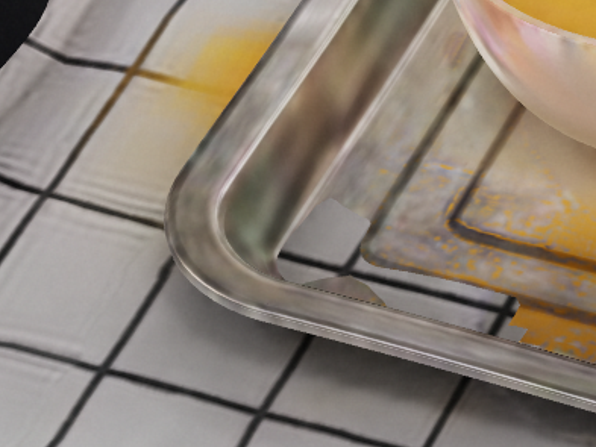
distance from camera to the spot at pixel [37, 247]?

About 33.9in

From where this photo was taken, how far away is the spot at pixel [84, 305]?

About 33.2in

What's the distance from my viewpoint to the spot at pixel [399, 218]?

About 33.8in

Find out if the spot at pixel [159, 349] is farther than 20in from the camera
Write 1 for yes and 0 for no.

1

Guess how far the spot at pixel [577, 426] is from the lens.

About 31.7in

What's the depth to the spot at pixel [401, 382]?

About 32.3in

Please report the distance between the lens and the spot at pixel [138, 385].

About 32.4in

